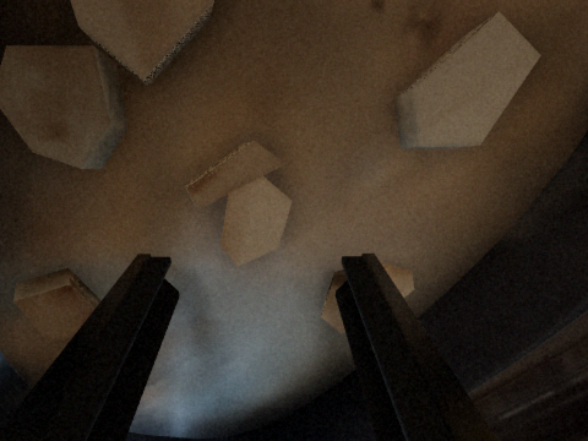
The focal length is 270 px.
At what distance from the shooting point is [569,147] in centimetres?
13.3

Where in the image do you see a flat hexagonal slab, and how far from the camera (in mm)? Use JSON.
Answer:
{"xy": [244, 214], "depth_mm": 99}

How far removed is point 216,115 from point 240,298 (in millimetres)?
95

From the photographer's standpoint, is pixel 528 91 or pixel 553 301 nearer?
pixel 528 91

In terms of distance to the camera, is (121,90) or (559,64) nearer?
(121,90)

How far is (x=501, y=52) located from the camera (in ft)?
0.290

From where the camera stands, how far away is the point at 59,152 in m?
0.075

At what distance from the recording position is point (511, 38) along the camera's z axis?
87 millimetres

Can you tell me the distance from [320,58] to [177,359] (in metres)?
0.176

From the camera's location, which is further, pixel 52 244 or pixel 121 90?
pixel 52 244

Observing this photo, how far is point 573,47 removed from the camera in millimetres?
107

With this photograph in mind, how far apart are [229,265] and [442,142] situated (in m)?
0.102

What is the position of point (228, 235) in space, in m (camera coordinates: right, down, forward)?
(-0.027, 0.006, 0.103)

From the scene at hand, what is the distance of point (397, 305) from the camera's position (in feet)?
0.262

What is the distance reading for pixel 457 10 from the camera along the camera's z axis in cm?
9.3

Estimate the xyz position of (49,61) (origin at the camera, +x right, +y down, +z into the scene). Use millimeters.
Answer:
(-65, -42, 64)

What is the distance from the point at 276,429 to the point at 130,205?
22.4 centimetres

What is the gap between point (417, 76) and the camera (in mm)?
101
